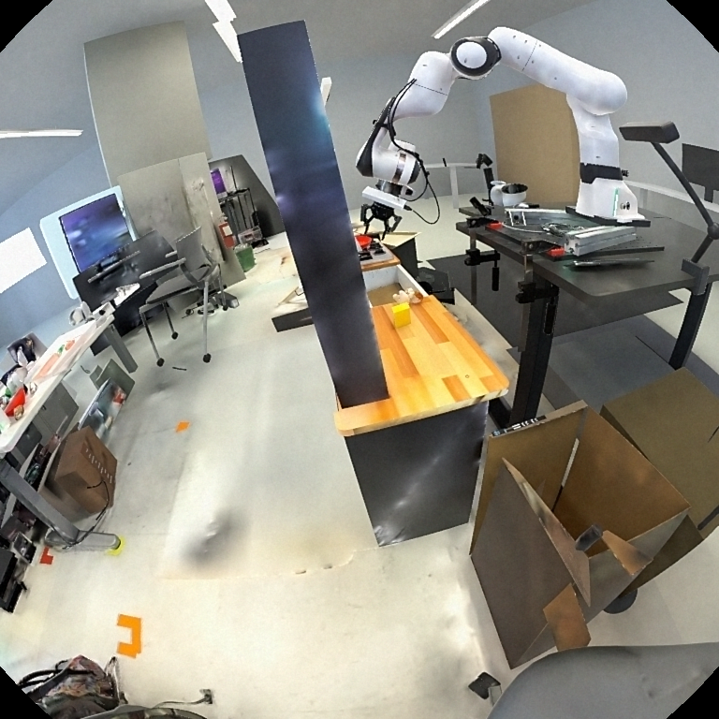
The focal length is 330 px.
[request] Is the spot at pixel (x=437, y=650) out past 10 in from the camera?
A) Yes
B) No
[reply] A
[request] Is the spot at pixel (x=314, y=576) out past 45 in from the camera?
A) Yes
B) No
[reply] B
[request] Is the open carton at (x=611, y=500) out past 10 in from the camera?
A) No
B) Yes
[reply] B
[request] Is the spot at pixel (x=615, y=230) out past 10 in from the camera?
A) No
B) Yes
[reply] B
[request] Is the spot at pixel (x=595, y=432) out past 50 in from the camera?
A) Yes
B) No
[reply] B
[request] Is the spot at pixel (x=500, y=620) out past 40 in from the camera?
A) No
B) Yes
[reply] A
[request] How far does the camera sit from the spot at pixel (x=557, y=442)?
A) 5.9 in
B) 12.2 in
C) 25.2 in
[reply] C
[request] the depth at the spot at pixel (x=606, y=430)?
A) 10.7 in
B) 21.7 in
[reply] B
